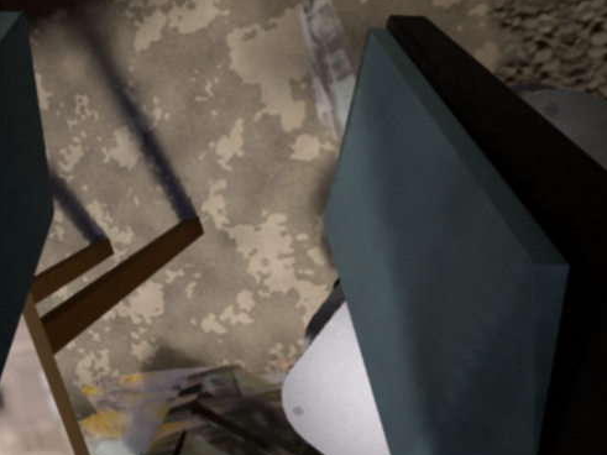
Query: Distance between the point at (565, 124) and the point at (364, 218) please
[cm]
Result: 61 cm
Query: Quick check: how far is the point at (348, 293) from the point at (516, 218) in cm?
Result: 3 cm
Query: The point at (425, 327) — depth in cm?
Result: 5 cm
Query: Depth check: which is nearer the camera, the point at (565, 124) or the point at (516, 218)?
Result: the point at (516, 218)
Query: How far is the point at (534, 200) from where the picture was taken in cm?
Result: 4 cm
Query: I want to know how far the point at (425, 327) is from the point at (4, 280). [cm]
Result: 4 cm
Query: What's the distance to the point at (348, 293) from the camera position in cm?
Result: 7 cm
